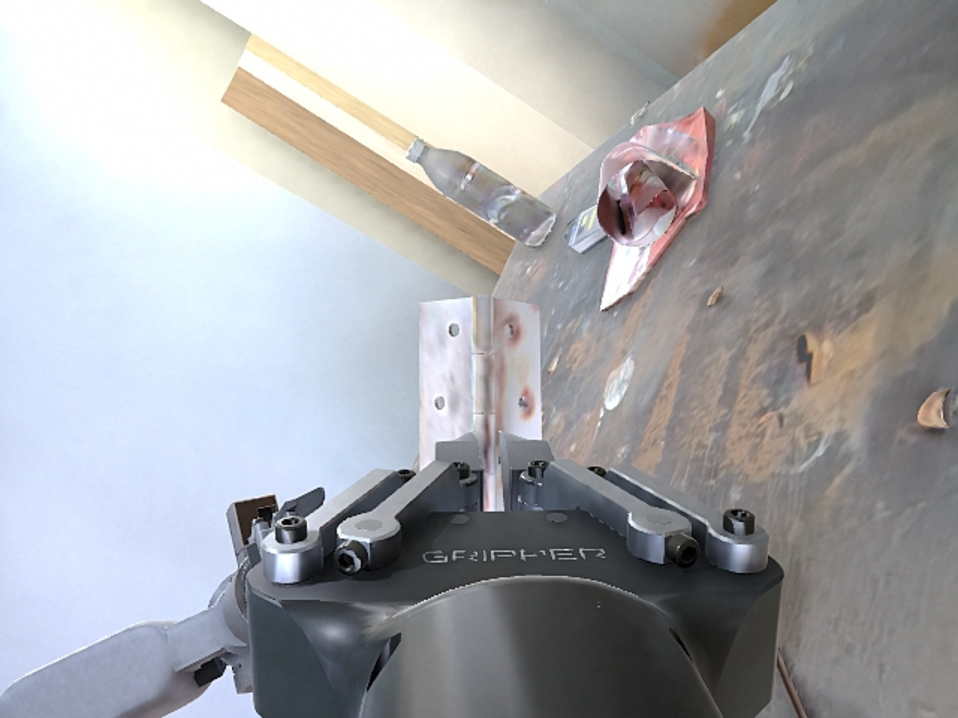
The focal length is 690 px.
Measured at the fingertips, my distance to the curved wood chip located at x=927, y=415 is 19.4 cm.
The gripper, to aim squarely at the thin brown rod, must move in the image down.
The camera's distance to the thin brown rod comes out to 27.9 cm.
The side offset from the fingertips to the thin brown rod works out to 12.8 cm right.
